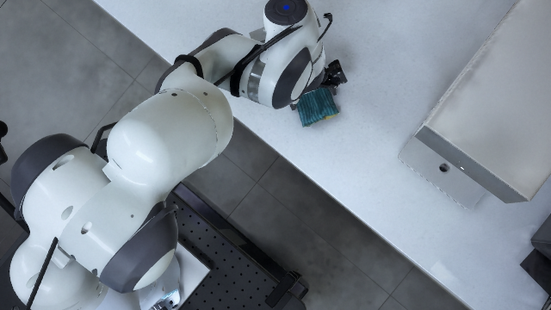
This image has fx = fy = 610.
From the viewpoint of this photo, the spot at pixel <37, 33> is 227cm away.
From the viewpoint of this photo, the spot at pixel <543, 280> is 119cm away.
From the viewpoint of this photo, the spot at pixel <87, 234> is 68cm away.
